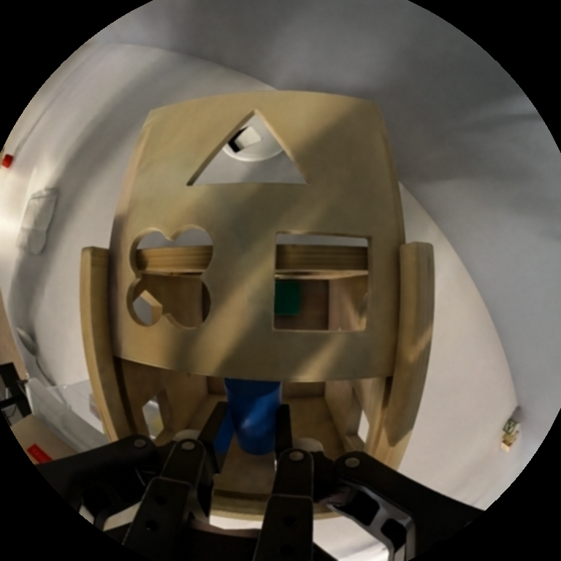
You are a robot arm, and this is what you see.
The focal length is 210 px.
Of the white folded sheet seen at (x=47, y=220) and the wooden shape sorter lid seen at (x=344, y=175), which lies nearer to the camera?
The wooden shape sorter lid
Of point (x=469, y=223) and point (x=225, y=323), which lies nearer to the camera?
Point (x=225, y=323)
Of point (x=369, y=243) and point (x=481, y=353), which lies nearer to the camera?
Point (x=369, y=243)
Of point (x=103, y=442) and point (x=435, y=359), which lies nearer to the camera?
Point (x=103, y=442)
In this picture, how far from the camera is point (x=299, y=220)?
7.3cm
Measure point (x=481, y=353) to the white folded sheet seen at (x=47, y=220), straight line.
74.9cm
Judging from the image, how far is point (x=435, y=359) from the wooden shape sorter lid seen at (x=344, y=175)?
24.8cm
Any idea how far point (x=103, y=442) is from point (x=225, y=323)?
14.8cm
